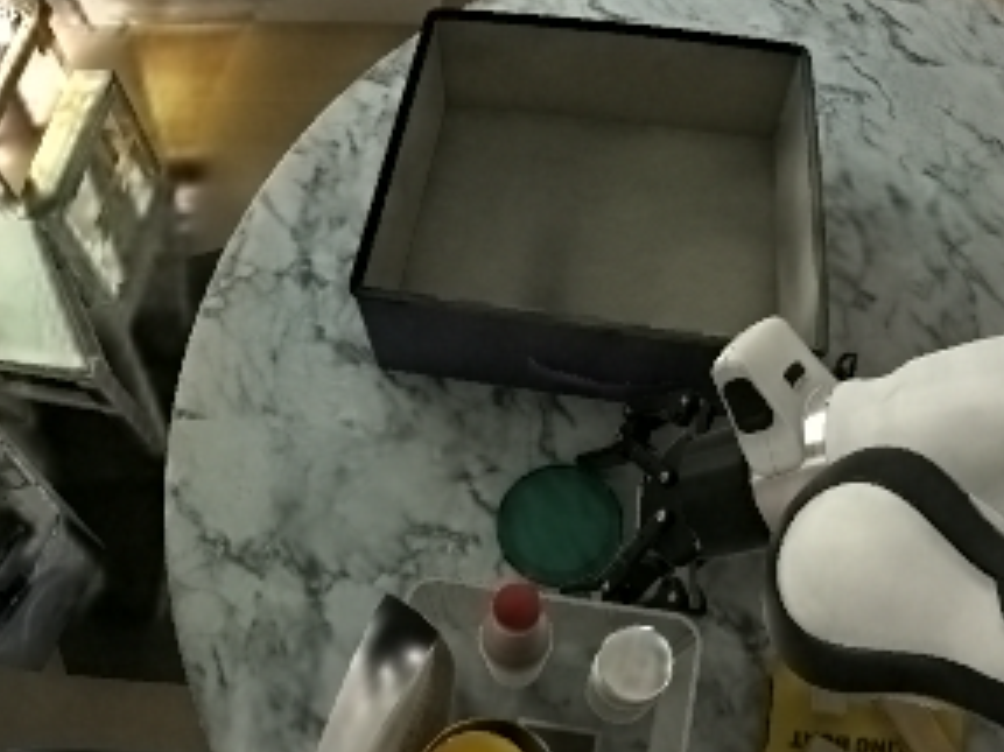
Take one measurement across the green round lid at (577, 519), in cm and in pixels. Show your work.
Actual size ≈ 8.7 cm
Edges: (497, 536), (622, 511)
Size in pixels = √((622 − 497)² + (536 − 511)²) = 127 px
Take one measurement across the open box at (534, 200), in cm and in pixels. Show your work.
Actual size ≈ 31.1 cm
Edges: (378, 181), (825, 237)
Size in pixels = √((825 − 378)² + (237 − 181)²) = 450 px
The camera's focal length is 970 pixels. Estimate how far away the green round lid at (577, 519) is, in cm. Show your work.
Depth = focal length × actual size ÷ size in pixels = 970 × 8.7 ÷ 127 = 66.4 cm
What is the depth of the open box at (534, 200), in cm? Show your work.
Depth = focal length × actual size ÷ size in pixels = 970 × 31.1 ÷ 450 = 67.0 cm
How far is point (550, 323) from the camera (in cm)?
59.3
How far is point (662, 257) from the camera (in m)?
0.732
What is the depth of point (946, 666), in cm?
28.8
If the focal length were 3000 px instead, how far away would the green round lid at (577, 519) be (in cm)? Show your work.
Depth = focal length × actual size ÷ size in pixels = 3000 × 8.7 ÷ 127 = 205.5 cm
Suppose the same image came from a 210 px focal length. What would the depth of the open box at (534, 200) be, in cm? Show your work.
Depth = focal length × actual size ÷ size in pixels = 210 × 31.1 ÷ 450 = 14.5 cm
